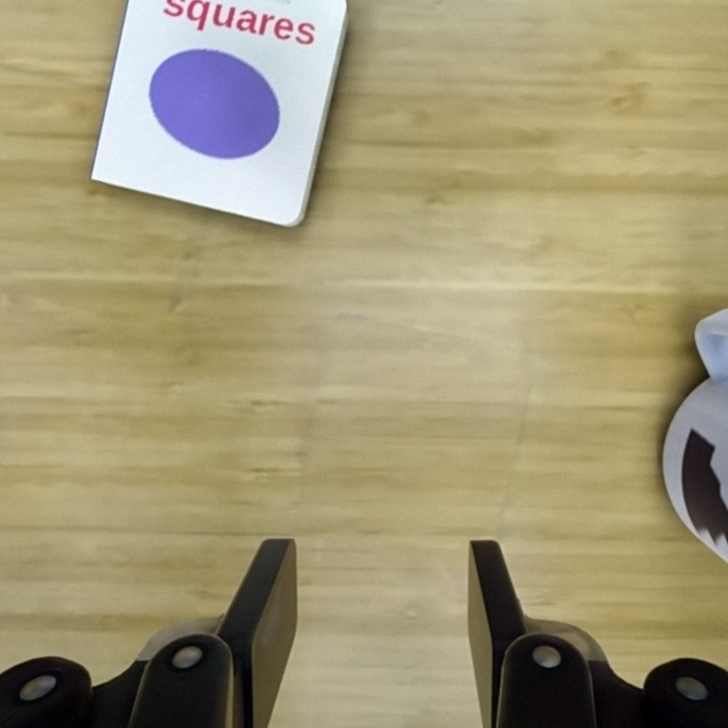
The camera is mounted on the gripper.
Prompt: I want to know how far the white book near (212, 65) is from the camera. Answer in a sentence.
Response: Measured from the camera, the white book near (212, 65) is 23.9 cm away.

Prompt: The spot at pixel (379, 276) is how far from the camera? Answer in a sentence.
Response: The estimated depth of the spot at pixel (379, 276) from the camera is 25.9 cm.

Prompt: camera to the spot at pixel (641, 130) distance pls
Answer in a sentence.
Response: By my estimate, the spot at pixel (641, 130) is 24.1 cm from the camera.

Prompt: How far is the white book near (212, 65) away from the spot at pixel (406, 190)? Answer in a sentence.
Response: The Euclidean distance from the white book near (212, 65) to the spot at pixel (406, 190) measures 9.6 cm.

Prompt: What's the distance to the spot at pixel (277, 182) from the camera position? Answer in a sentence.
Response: From where the picture was taken, the spot at pixel (277, 182) is about 24.3 cm away.

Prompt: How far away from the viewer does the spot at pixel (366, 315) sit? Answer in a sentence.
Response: The spot at pixel (366, 315) has a depth from the camera of 26.2 cm.

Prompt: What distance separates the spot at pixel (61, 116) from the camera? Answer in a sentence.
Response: The camera sees the spot at pixel (61, 116) at a depth of 25.9 cm.

